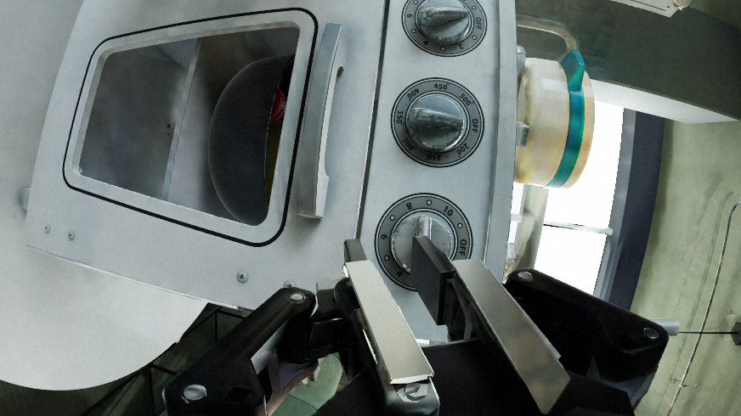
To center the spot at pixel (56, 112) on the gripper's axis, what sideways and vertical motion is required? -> The sideways and vertical offset from the gripper's axis to the spot at pixel (56, 112) is 262 millimetres to the left and 63 millimetres up.
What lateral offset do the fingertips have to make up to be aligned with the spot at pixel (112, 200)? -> 183 millimetres to the left to line up with the spot at pixel (112, 200).
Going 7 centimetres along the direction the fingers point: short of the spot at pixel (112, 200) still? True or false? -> True
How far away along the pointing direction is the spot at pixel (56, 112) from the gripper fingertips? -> Still 169 millimetres.
